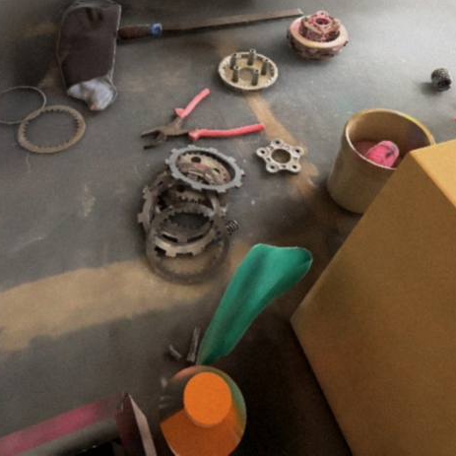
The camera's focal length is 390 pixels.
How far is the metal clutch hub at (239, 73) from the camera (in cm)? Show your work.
Actual size ≈ 10.7 cm
Edge pixels: (220, 78), (275, 65)
Size in pixels = sqrt((275 - 220)^2 + (78 - 65)^2) = 57 px
Depth = focal length * actual size / size in pixels = 390 * 10.7 / 57 = 73.2 cm
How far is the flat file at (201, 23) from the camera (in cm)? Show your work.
Actual size ≈ 39.2 cm
Edge pixels: (117, 34), (301, 11)
Size in pixels = sqrt((301 - 117)^2 + (34 - 11)^2) = 185 px
Depth = focal length * actual size / size in pixels = 390 * 39.2 / 185 = 82.6 cm
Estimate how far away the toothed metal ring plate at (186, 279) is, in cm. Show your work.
Actual size ≈ 11.1 cm
Edge pixels: (145, 242), (229, 242)
Size in pixels = 229 - 145 = 84 px
Depth = focal length * actual size / size in pixels = 390 * 11.1 / 84 = 51.5 cm
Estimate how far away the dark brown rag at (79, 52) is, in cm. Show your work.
Actual size ≈ 11.2 cm
Edge pixels: (56, 51), (115, 54)
Size in pixels = sqrt((115 - 56)^2 + (54 - 51)^2) = 59 px
Depth = focal length * actual size / size in pixels = 390 * 11.2 / 59 = 74.0 cm
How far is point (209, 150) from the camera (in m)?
0.612
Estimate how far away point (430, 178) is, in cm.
21.1
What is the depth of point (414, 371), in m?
0.266
